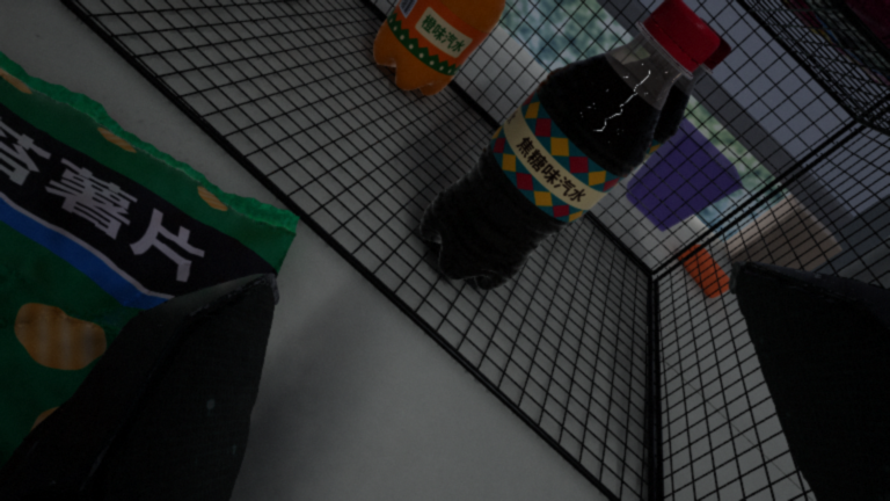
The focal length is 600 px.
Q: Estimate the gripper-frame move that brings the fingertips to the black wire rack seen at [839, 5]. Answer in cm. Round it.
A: right 15 cm / up 2 cm / forward 17 cm
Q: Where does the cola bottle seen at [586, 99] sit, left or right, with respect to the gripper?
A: right
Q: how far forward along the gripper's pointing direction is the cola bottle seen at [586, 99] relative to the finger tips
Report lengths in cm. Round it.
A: 15 cm
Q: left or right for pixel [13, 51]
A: left
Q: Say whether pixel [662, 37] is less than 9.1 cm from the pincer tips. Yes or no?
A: no
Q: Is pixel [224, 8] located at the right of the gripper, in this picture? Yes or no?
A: no
